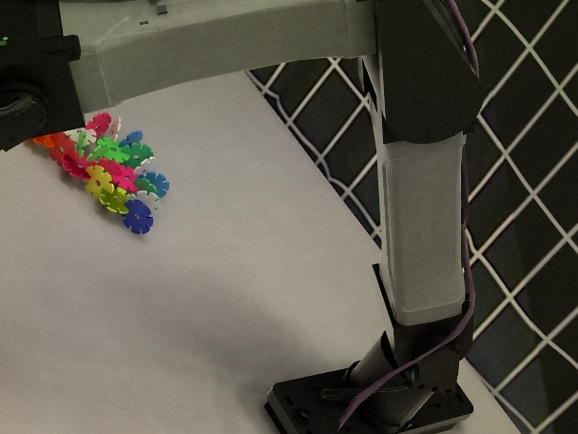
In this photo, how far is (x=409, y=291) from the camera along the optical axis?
3.220ft

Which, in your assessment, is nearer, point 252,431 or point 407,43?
point 407,43

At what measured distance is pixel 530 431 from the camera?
1250 mm

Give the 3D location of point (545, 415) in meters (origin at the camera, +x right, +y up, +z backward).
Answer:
(0.236, -0.182, -1.237)

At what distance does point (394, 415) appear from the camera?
1.09m

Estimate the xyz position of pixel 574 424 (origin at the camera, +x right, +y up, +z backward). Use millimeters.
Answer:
(259, -188, -1218)

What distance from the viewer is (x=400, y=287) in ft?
3.22

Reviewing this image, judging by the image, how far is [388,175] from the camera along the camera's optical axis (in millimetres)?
902

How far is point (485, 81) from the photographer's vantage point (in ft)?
4.12

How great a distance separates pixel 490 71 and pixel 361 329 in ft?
0.88

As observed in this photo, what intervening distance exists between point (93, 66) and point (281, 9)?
0.11 m

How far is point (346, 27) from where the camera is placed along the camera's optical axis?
0.79 meters

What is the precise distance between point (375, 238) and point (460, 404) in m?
0.25

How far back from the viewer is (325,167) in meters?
1.39

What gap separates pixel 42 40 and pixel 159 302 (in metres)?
0.39

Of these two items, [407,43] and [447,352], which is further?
[447,352]

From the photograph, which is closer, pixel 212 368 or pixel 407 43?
pixel 407 43

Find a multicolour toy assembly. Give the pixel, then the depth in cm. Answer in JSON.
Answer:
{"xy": [133, 203], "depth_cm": 114.8}
